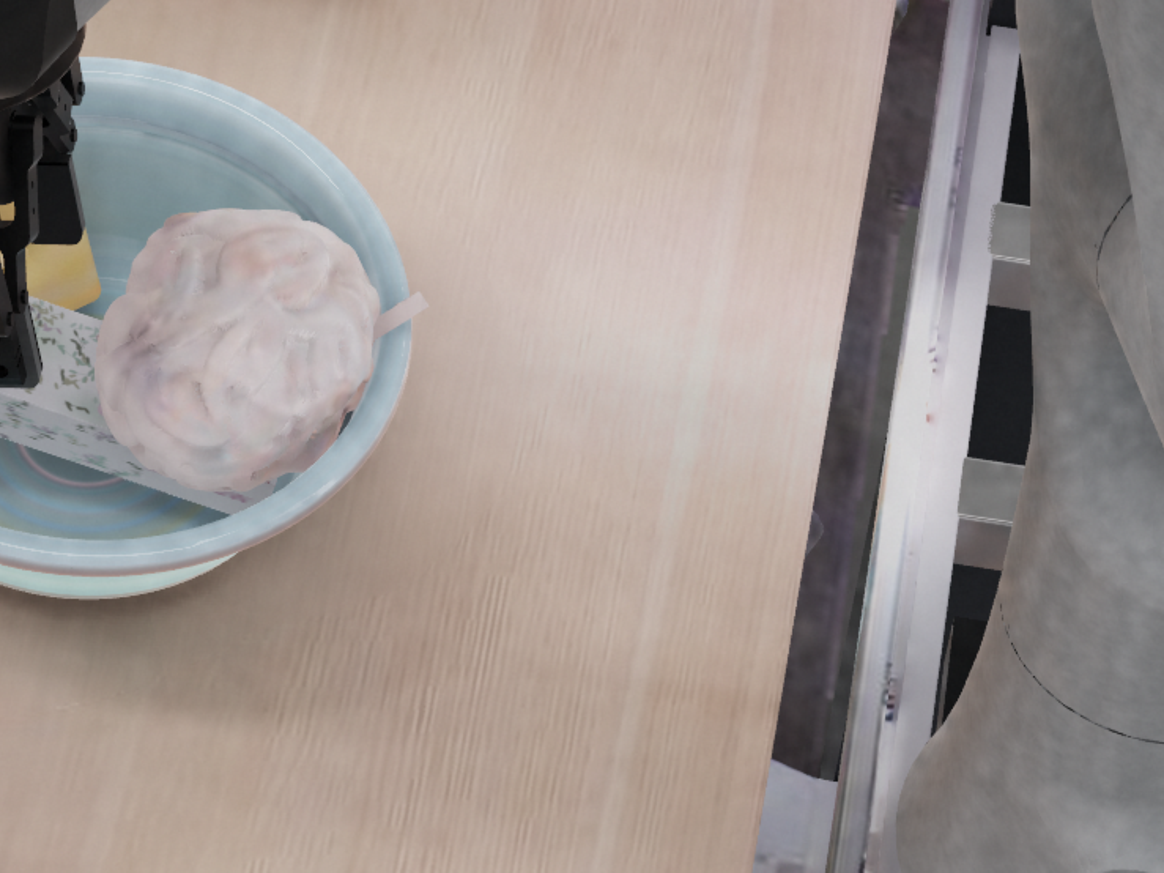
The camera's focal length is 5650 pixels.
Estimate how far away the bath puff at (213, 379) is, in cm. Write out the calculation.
True span ~ 10.5 cm
Edge pixels: (152, 469), (320, 225)
Span in pixels = sqrt((320 - 152)**2 + (469 - 225)**2) = 296 px
Distance from the camera = focal length * true span / span in pixels = 5650 * 10.5 / 296 = 200.4 cm
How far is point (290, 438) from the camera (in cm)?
197.2
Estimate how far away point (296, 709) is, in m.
1.991
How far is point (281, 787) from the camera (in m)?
1.969
